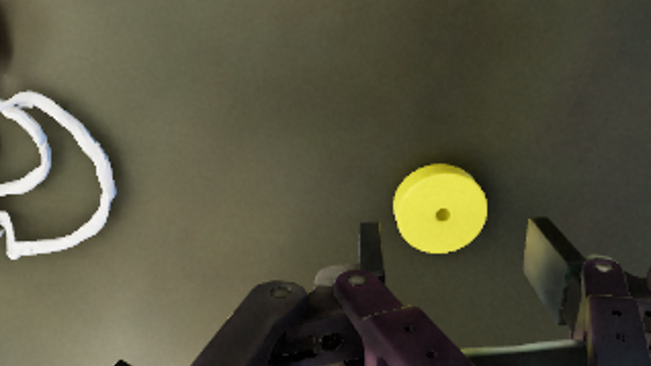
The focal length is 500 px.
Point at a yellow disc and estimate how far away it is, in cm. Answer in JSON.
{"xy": [435, 203], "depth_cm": 19.1}
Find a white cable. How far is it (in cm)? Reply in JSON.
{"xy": [78, 129], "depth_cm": 18.1}
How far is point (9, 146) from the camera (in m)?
0.191
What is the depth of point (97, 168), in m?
0.188
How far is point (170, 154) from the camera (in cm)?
19.4
